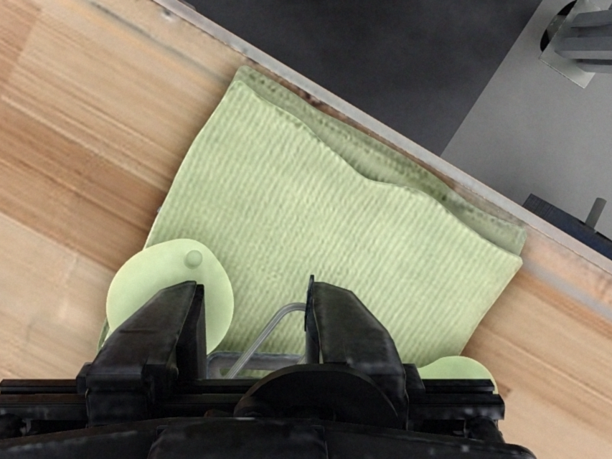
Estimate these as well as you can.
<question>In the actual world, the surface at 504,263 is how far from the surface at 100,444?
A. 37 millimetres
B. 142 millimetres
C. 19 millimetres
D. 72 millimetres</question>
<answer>B</answer>
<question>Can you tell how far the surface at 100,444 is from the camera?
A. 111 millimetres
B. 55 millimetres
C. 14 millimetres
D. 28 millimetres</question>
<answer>A</answer>
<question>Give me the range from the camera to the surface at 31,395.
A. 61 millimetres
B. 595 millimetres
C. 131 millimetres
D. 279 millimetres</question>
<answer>C</answer>
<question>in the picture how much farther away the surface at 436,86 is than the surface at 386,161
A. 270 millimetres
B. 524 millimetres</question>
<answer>B</answer>
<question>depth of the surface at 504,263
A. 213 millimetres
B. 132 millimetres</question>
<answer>A</answer>
